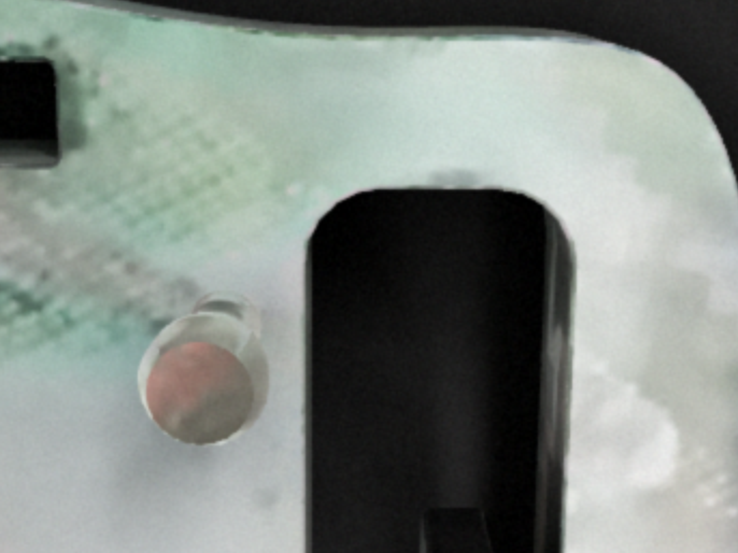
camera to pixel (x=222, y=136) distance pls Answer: around 14.4 cm
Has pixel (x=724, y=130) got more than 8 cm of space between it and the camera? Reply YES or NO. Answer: YES
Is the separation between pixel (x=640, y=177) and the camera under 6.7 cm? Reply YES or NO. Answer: NO
